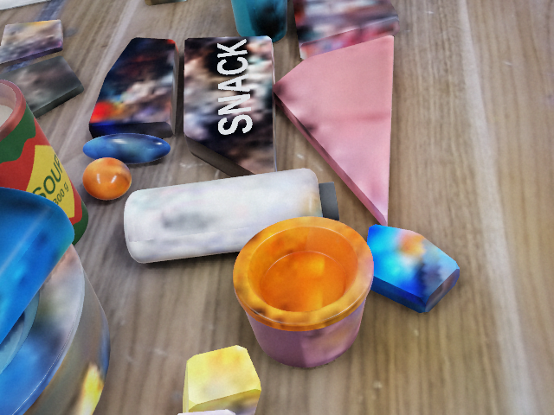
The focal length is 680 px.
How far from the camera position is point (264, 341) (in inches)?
12.30

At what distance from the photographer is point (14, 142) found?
1.108 ft

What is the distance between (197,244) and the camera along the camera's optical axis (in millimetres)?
357

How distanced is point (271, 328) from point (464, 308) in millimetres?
99

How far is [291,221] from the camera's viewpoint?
32.8 cm

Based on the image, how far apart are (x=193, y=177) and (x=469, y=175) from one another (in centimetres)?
16.8

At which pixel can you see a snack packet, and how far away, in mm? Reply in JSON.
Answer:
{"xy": [217, 87], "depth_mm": 462}

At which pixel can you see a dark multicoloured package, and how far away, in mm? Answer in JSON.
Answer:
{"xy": [141, 92], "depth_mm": 475}

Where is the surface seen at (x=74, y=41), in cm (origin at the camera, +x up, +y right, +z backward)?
(14.0, -17.1, -57.0)

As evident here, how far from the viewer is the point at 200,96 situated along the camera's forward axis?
18.04 inches

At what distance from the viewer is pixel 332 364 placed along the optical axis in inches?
12.51

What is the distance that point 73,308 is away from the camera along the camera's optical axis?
0.975ft

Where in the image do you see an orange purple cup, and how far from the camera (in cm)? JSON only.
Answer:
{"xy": [320, 302], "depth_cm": 30.6}

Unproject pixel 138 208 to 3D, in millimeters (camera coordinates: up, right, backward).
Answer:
(-1, -74, -362)

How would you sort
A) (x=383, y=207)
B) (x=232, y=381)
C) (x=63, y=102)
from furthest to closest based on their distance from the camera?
(x=63, y=102) > (x=383, y=207) > (x=232, y=381)

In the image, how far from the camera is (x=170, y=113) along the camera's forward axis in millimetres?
454

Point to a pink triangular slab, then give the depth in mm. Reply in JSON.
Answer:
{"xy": [341, 115], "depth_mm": 431}

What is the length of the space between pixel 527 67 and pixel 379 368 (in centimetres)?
25.3

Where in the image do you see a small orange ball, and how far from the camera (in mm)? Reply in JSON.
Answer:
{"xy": [112, 186], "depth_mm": 408}

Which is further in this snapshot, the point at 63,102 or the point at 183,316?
the point at 63,102

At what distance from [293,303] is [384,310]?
2.11 inches

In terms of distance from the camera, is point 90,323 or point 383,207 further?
point 383,207

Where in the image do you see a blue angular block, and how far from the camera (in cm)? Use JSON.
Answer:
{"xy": [408, 279], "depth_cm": 33.0}
